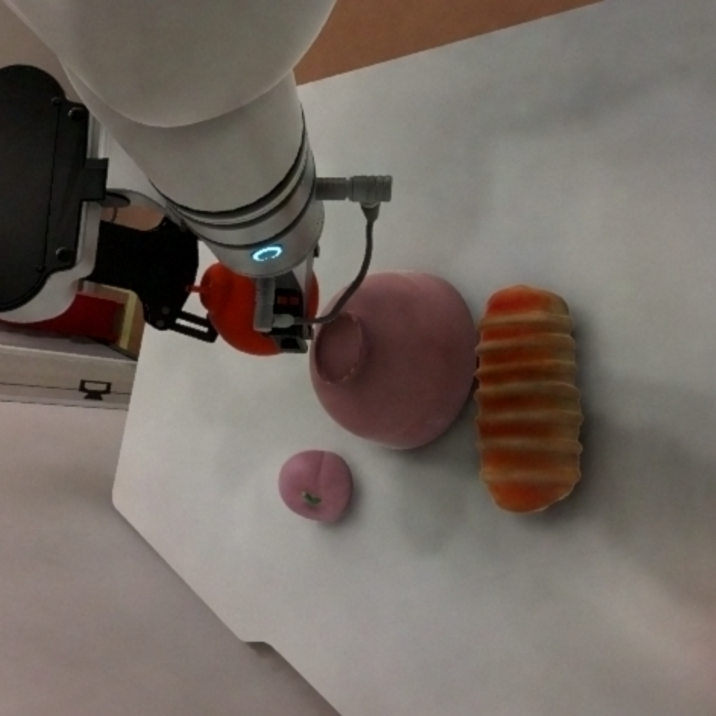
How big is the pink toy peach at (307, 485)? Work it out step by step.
Actual size ≈ 6.6 cm
Opposite edges: (277, 485), (353, 485)
Apparent size = 353 - 277 = 76 px
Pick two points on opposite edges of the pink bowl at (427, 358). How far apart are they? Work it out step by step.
Actual size ≈ 13.8 cm
Opposite edges: (392, 271), (392, 448)
Apparent size = 448 - 271 = 177 px
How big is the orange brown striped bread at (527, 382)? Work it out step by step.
Actual size ≈ 14.1 cm
Opposite edges: (524, 285), (532, 512)
Apparent size = √((532 - 524)² + (512 - 285)²) = 227 px
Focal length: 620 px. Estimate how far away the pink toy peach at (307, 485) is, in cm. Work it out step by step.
Depth = focal length × actual size / apparent size = 620 × 6.6 / 76 = 53.8 cm
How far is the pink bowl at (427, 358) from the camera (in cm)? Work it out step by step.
Depth = focal length × actual size / apparent size = 620 × 13.8 / 177 = 48.3 cm
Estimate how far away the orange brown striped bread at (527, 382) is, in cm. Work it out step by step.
Depth = focal length × actual size / apparent size = 620 × 14.1 / 227 = 38.5 cm
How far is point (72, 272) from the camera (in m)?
0.233
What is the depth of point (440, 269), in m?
0.500
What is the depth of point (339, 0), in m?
1.917
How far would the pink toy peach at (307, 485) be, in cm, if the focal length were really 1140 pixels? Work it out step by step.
Depth = focal length × actual size / apparent size = 1140 × 6.6 / 76 = 99.0 cm
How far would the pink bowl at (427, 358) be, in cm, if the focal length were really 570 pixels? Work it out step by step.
Depth = focal length × actual size / apparent size = 570 × 13.8 / 177 = 44.4 cm
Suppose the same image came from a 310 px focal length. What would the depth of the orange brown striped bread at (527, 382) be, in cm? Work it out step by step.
Depth = focal length × actual size / apparent size = 310 × 14.1 / 227 = 19.3 cm
